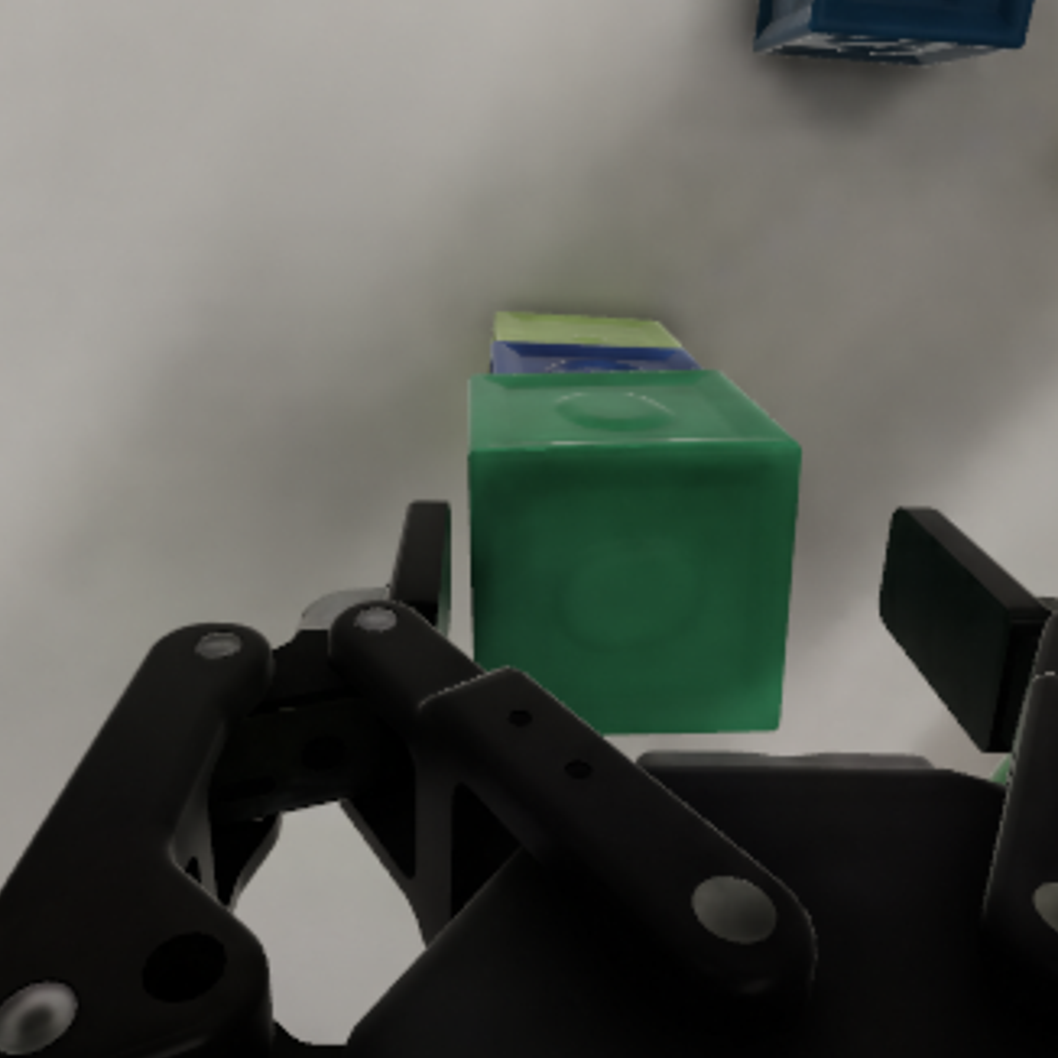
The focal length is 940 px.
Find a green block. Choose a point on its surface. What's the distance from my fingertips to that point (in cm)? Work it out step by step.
Where the fingertips would meet: at (657, 530), depth: about 17.1 cm
Green block: at (683, 481), depth: about 15.3 cm
Forward = object depth - fingertip depth = 15.3 - 17.1 = -1.8 cm
Right of the fingertips: about 0.1 cm
Down from the fingertips: about -1.0 cm
Distance = sqrt(forward^2 + right^2 + down^2) = sqrt((-1.8)^2 + 0.1^2 + (-1.0)^2) = 2.1 cm
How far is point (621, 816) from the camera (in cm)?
7.8
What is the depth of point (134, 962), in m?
0.070
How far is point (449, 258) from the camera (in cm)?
30.2
